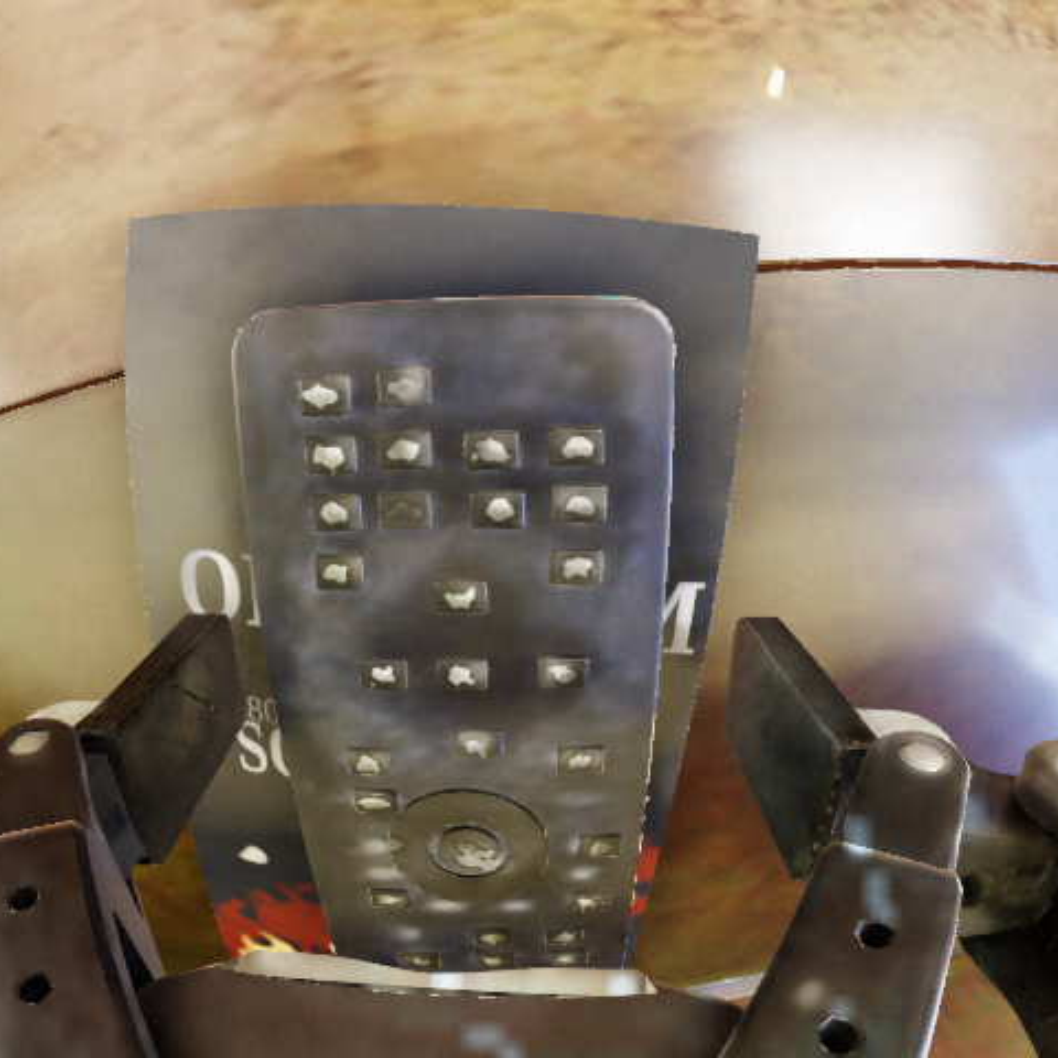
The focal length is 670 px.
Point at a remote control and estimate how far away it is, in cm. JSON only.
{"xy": [406, 587], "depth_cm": 9.0}
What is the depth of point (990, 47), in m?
0.114
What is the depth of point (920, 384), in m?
0.133
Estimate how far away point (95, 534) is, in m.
0.145
